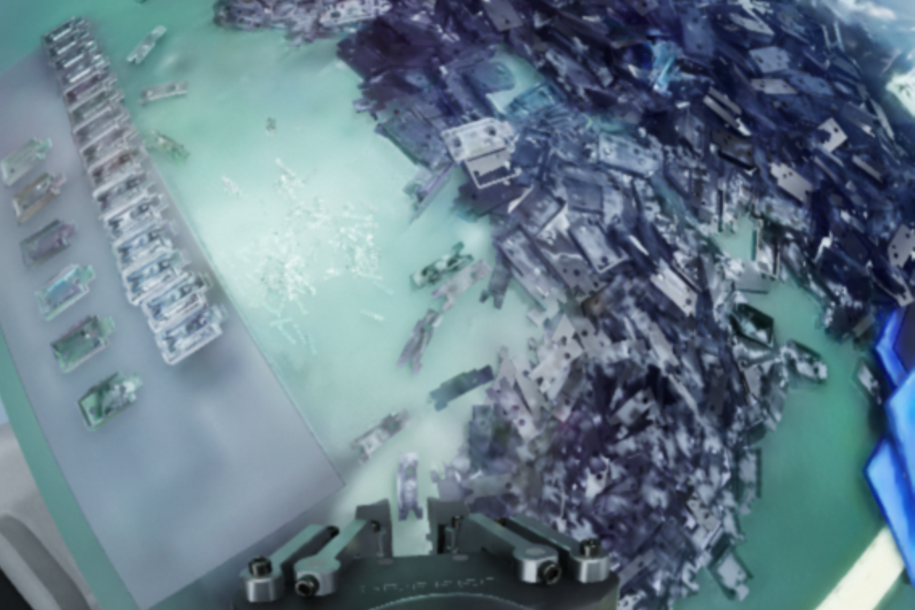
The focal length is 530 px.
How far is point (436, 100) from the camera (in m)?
0.267
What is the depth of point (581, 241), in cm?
26.4
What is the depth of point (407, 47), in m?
0.271
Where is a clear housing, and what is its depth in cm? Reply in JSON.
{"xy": [170, 292], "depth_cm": 24.7}
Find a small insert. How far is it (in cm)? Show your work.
Position in the image: (404, 496)
Edges: (405, 451), (410, 509)
Size in the image = sqrt((410 - 405)**2 + (509 - 451)**2) = 58 px
True size ~ 2.7 cm
Distance = focal length * true size / size in the image = 530 * 2.7 / 58 = 24.7 cm
